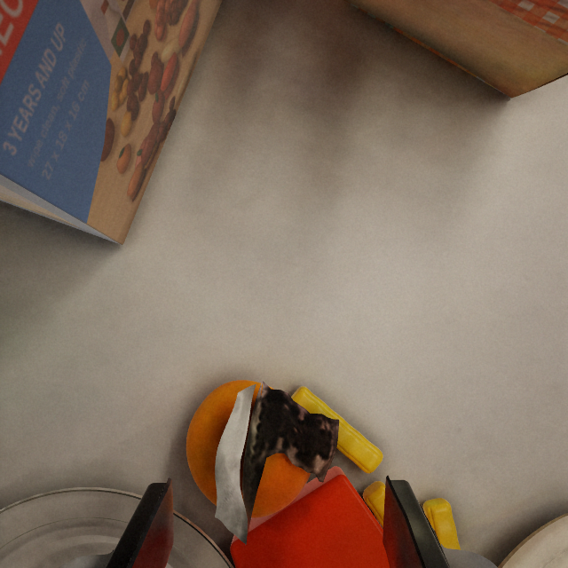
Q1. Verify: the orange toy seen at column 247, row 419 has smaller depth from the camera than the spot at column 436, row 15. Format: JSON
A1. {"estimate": true}

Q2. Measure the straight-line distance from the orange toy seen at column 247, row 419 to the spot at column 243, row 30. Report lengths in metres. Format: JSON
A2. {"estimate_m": 0.205}

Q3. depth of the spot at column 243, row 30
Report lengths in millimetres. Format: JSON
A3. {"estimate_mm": 236}

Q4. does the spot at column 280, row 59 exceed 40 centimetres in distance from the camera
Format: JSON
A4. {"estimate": false}

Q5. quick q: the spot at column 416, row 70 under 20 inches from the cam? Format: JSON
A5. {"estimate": true}

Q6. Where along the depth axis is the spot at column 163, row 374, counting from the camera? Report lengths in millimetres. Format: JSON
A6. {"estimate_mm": 216}

